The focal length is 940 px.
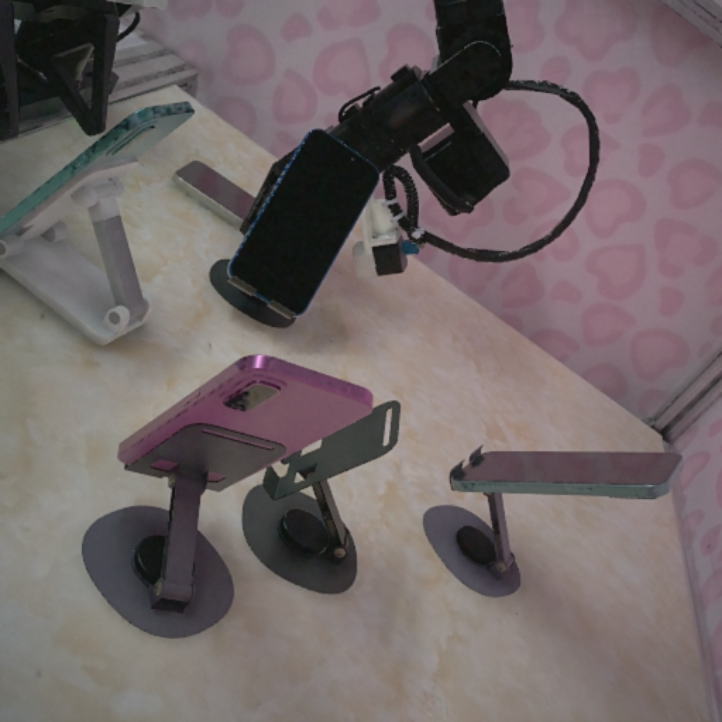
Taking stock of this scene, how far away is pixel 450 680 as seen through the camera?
0.571 meters

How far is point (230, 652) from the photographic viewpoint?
0.489 metres

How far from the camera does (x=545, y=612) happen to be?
686mm

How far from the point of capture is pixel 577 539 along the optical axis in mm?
799

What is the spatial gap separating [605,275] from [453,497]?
51.6 centimetres

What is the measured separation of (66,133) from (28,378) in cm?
34.8

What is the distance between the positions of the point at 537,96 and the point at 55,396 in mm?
732

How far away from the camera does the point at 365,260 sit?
2.891 feet

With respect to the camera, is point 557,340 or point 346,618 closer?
point 346,618

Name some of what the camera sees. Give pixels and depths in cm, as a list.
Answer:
- white phone stand (38, 244): 65.5 cm

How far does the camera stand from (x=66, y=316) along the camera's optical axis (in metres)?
0.619

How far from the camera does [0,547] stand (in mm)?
457

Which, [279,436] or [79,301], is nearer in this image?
[279,436]

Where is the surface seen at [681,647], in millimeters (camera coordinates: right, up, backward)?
(261, -233, -761)

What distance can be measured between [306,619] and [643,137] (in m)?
0.764

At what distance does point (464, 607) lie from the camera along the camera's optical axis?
635 millimetres

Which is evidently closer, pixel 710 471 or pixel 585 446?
pixel 585 446

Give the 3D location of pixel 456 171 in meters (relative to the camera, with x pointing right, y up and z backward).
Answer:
(0.084, 0.168, -0.830)
